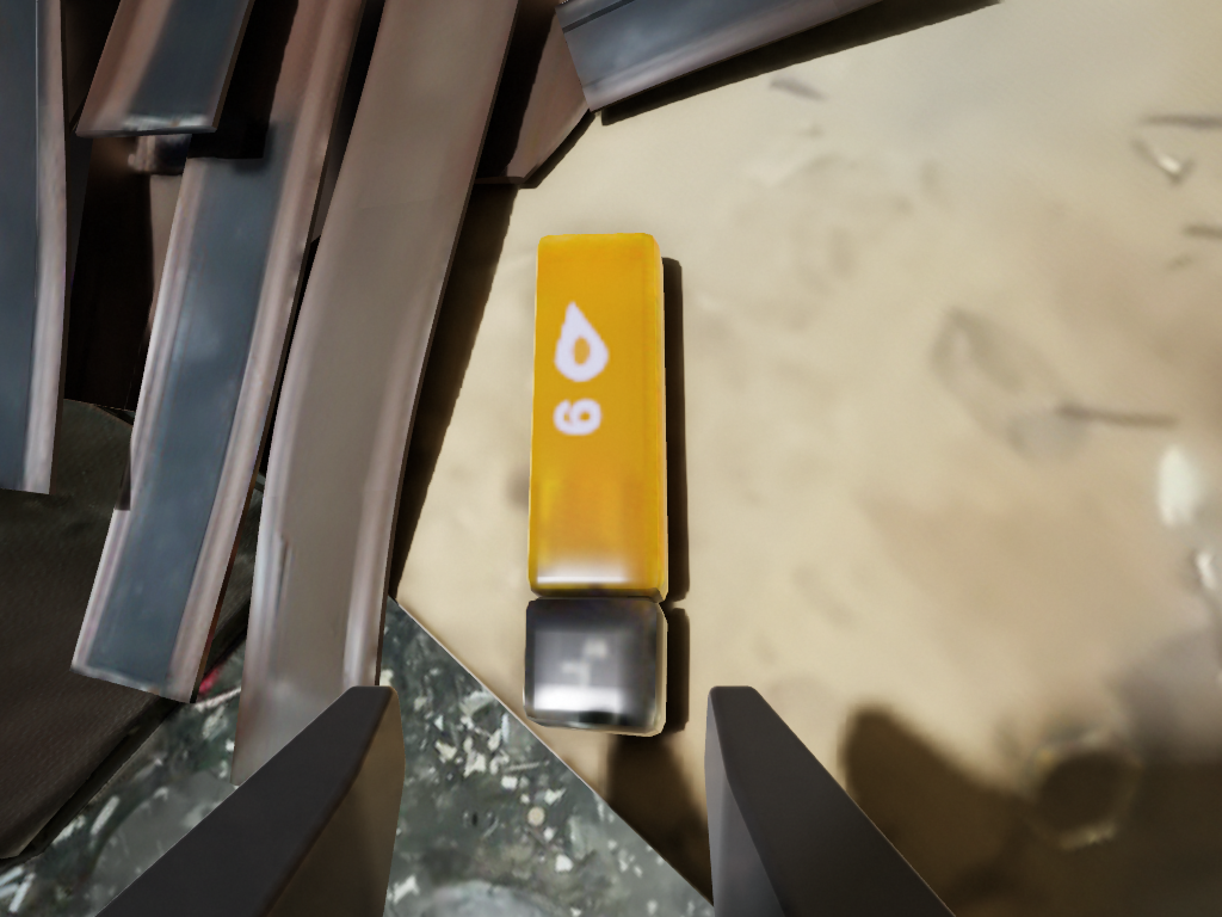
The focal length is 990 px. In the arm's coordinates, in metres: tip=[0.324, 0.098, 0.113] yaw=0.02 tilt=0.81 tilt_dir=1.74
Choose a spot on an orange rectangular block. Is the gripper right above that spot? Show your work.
Orange rectangular block: pixel (616, 545)
Spot straight below the gripper: (627, 757)
Offset right in the picture ≈ 0.000 m
Offset up in the picture ≈ 0.028 m
Picture right, in the arm's axes = (cos(yaw), sin(yaw)) = (cos(0.02), sin(0.02)) = (1.000, 0.020)
Picture up, in the arm's axes = (-sin(yaw), cos(yaw)) = (-0.020, 1.000)
Move = offset right × picture right + offset up × picture up = 0.000 × (1.000, 0.020) + 0.028 × (-0.020, 1.000) = (-0.001, 0.028) m
New position = tip + move = (0.324, 0.098) + (-0.001, 0.028) = (0.323, 0.126) m
Distance to move = √((-0.001)² + 0.028²) = 0.028 m
Lined up (within 0.02 m)? 0.028 ≥ 0.02, so no
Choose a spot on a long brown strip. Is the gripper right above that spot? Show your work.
Long brown strip: pixel (415, 226)
Spot straight below the gripper: (627, 757)
Offset right in the picture ≈ -0.033 m
Offset up in the picture ≈ 0.082 m
Picture right, in the arm's axes = (cos(yaw), sin(yaw)) = (cos(0.02), sin(0.02)) = (1.000, 0.020)
Picture up, in the arm's axes = (-sin(yaw), cos(yaw)) = (-0.020, 1.000)
Move = offset right × picture right + offset up × picture up = -0.033 × (1.000, 0.020) + 0.082 × (-0.020, 1.000) = (-0.035, 0.081) m
New position = tip + move = (0.324, 0.098) + (-0.035, 0.081) = (0.289, 0.179) m
Distance to move = √((-0.035)² + 0.081²) = 0.088 m
Lined up (within 0.02 m)? 0.088 ≥ 0.02, so no
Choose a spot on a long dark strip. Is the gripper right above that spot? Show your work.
Long dark strip: pixel (149, 78)
Spot straight below the gripper: (627, 757)
Offset right in the picture ≈ -0.074 m
Offset up in the picture ≈ 0.104 m
Picture right, in the arm's axes = (cos(yaw), sin(yaw)) = (cos(0.02), sin(0.02)) = (1.000, 0.020)
Picture up, in the arm's axes = (-sin(yaw), cos(yaw)) = (-0.020, 1.000)
Move = offset right × picture right + offset up × picture up = -0.074 × (1.000, 0.020) + 0.104 × (-0.020, 1.000) = (-0.076, 0.103) m
New position = tip + move = (0.324, 0.098) + (-0.076, 0.103) = (0.248, 0.201) m
Distance to move = √((-0.076)² + 0.103²) = 0.128 m
Lined up (within 0.02 m)? 0.128 ≥ 0.02, so no
